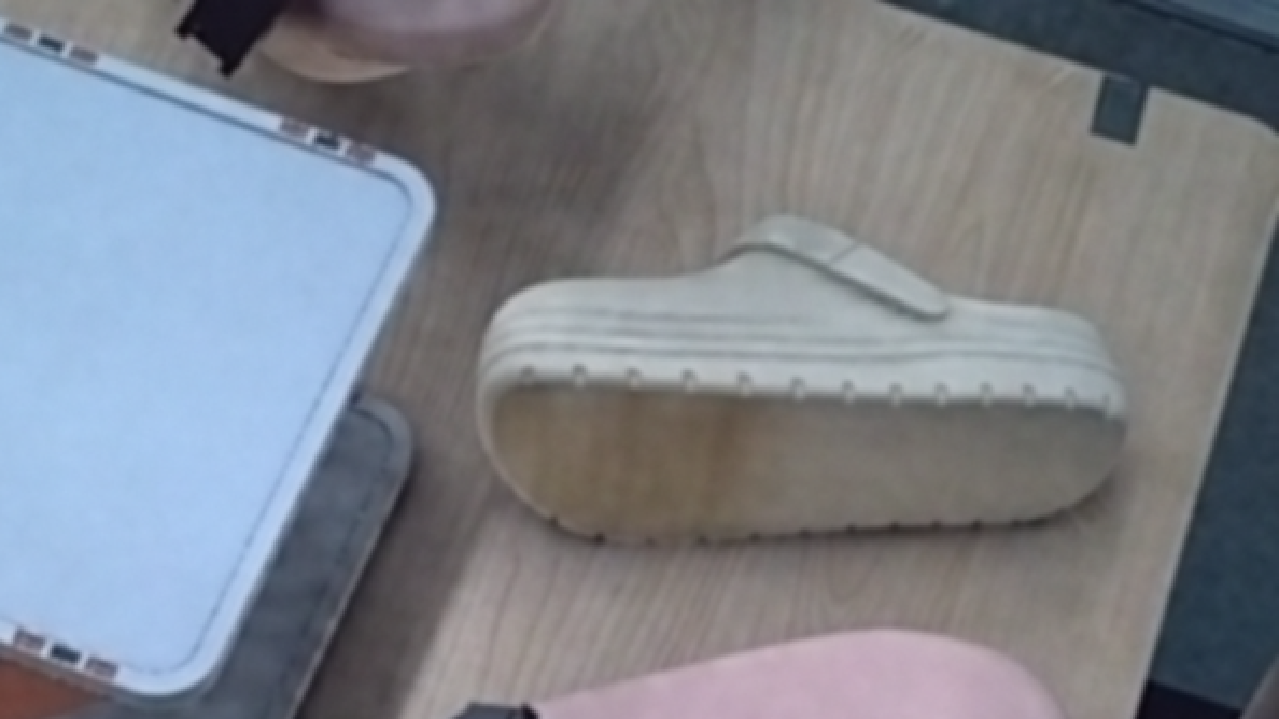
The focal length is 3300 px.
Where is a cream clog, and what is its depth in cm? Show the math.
Pixel: (631, 444)
Edge pixels: (478, 394), (1112, 355)
Apparent size = sqrt((1112 - 478)^2 + (394 - 355)^2) = 635 px
Actual size ≈ 25.4 cm
Depth = focal length * actual size / apparent size = 3300 * 25.4 / 635 = 132.0 cm
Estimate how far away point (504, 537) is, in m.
1.346
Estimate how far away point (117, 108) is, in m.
1.216
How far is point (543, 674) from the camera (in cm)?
132.0
